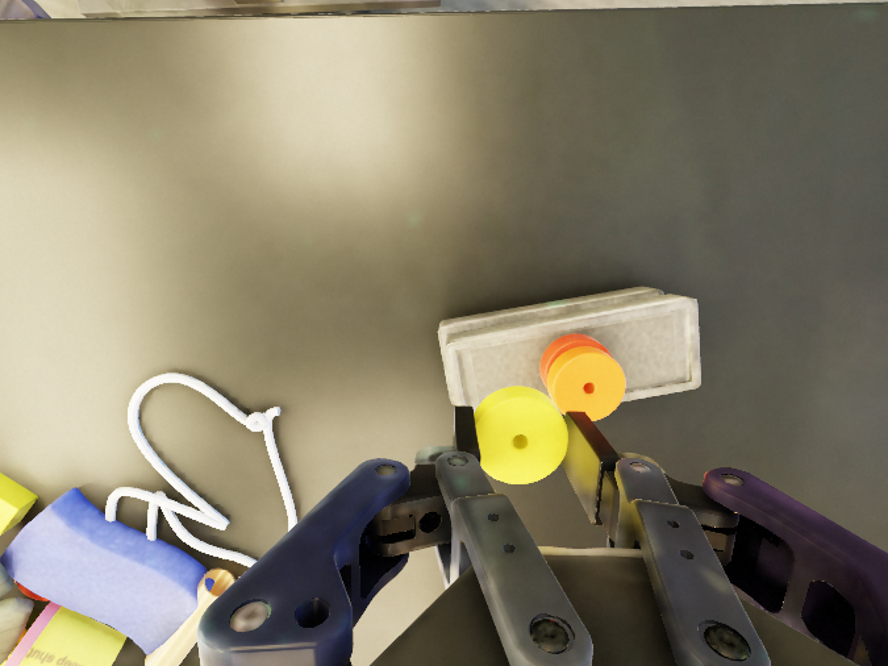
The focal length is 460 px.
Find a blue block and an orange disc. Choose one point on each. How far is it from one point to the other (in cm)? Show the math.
Blue block: at (96, 562), depth ≈ 29.4 cm
Orange disc: at (596, 374), depth ≈ 20.8 cm
Difference in the image plane ≈ 31.7 cm
Depth difference = 29.4 - 20.8 = 8.6 cm
Straight-line distance = sqrt(difference in the image plane^2 + depth difference^2) = sqrt(31.7^2 + 8.6^2) = 32.8 cm
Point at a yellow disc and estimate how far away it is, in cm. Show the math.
Location: (524, 421)
Opposite edges: (515, 385), (529, 483)
Size in the image = sqrt((529 - 515)^2 + (483 - 385)^2) = 99 px
True size ≈ 3.5 cm
Depth = focal length * true size / size in the image = 460 * 3.5 / 99 = 16.3 cm
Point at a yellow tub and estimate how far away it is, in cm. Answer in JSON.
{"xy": [83, 645], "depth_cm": 30.5}
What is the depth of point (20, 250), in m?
0.268
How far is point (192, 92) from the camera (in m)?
0.249
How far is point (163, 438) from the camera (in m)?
0.299
